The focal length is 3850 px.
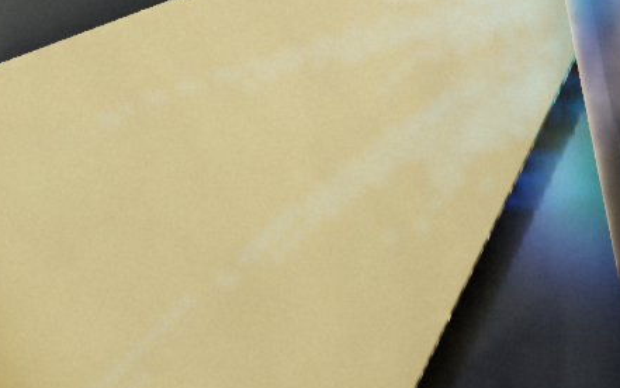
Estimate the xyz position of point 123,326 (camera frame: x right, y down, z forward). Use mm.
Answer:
(-25, 18, 520)

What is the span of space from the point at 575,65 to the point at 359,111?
0.032 m

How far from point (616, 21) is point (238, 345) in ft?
0.219

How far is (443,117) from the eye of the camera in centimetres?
53.1

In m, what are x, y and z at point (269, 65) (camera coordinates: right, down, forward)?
(-0.006, -0.018, 0.534)

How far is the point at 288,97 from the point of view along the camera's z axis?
0.532 metres

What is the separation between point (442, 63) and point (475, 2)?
1.1 centimetres

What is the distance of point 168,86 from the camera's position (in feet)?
1.750

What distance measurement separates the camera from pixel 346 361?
51.7cm

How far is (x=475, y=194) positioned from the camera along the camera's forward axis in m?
0.526

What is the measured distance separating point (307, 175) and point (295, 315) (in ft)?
0.068

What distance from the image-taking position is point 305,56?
535mm

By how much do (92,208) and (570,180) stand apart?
2.60 inches

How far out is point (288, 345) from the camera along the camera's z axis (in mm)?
518

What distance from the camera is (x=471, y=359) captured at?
52.2cm

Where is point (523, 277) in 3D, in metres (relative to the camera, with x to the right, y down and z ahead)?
(0.029, 0.011, 0.526)

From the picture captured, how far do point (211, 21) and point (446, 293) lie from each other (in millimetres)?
52

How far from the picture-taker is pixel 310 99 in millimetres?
532
